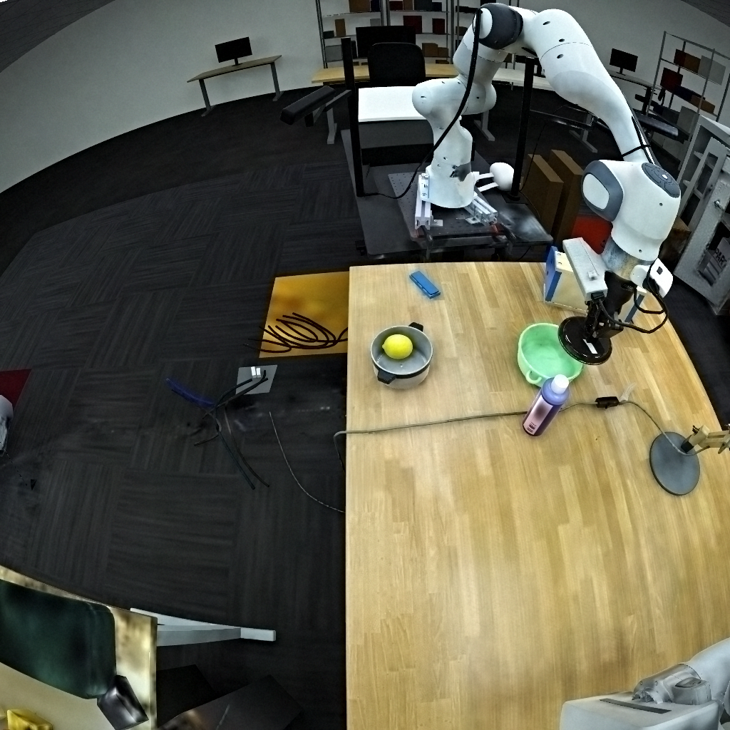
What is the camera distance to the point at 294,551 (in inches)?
50.03

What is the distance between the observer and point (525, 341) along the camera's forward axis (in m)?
0.793

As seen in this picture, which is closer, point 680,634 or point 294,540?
point 680,634

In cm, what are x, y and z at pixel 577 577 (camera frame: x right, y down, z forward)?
(36.7, 36.8, 51.0)

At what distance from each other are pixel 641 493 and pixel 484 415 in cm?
37.5

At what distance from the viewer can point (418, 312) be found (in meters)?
0.890

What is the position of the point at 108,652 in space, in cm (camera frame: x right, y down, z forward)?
(-41.2, 46.1, 37.9)

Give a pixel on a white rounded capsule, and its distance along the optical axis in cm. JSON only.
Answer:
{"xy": [503, 172], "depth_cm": 117.6}

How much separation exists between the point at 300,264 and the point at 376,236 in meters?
1.253

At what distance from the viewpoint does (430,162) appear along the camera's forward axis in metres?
1.398

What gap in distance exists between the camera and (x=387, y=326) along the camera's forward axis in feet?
2.858

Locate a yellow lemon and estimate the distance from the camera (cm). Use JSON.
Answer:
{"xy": [405, 345], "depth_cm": 77.2}

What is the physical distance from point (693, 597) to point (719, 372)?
1.884 m

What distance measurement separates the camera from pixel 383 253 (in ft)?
3.362

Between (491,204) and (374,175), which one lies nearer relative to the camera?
(491,204)

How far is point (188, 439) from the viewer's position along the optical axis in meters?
1.574

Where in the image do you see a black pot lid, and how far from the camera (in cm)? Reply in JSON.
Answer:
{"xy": [568, 333], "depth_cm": 66.7}

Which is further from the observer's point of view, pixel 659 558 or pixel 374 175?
pixel 374 175

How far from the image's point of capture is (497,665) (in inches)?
17.43

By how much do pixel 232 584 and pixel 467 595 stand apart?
1.048 m
